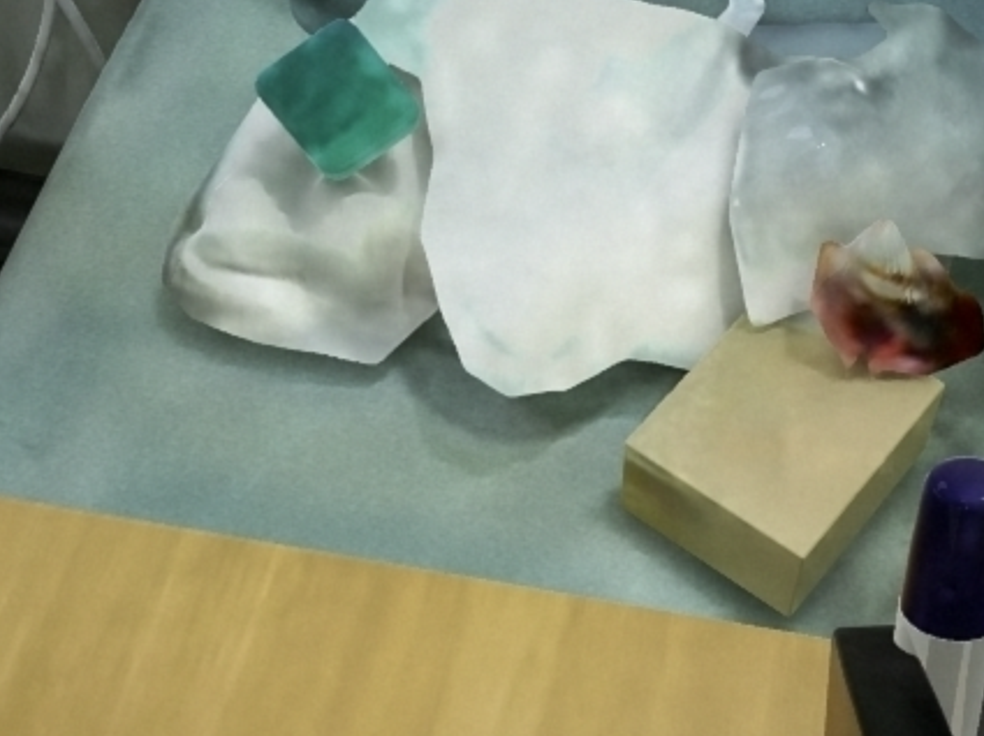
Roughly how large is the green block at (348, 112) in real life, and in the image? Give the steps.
Real size ≈ 6.0 cm
Endpoints: (296, 47), (381, 153)
Size in the image = sqrt((381 - 296)^2 + (153 - 47)^2) = 136 px
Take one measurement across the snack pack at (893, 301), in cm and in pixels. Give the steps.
Real size ≈ 6.1 cm
Endpoints: (824, 330), (951, 278)
Size in the image = sqrt((951 - 824)^2 + (330 - 278)^2) = 137 px
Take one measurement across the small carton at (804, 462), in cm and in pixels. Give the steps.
Real size ≈ 10.4 cm
Endpoints: (690, 371), (870, 515)
Size in the image = sqrt((870 - 690)^2 + (515 - 371)^2) = 231 px
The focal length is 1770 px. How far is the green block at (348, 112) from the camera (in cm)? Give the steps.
Depth = focal length * real size / size in the image = 1770 * 6.0 / 136 = 78.1 cm
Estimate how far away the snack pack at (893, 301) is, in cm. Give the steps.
Depth = focal length * real size / size in the image = 1770 * 6.1 / 137 = 78.8 cm
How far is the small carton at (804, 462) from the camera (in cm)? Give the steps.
Depth = focal length * real size / size in the image = 1770 * 10.4 / 231 = 79.7 cm
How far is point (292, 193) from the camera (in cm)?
85.2
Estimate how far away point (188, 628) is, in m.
0.44
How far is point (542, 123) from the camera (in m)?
0.84
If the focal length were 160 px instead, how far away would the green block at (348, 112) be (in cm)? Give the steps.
Depth = focal length * real size / size in the image = 160 * 6.0 / 136 = 7.1 cm
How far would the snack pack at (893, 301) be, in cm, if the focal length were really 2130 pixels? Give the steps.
Depth = focal length * real size / size in the image = 2130 * 6.1 / 137 = 94.8 cm
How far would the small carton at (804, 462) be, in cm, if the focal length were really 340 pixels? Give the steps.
Depth = focal length * real size / size in the image = 340 * 10.4 / 231 = 15.3 cm
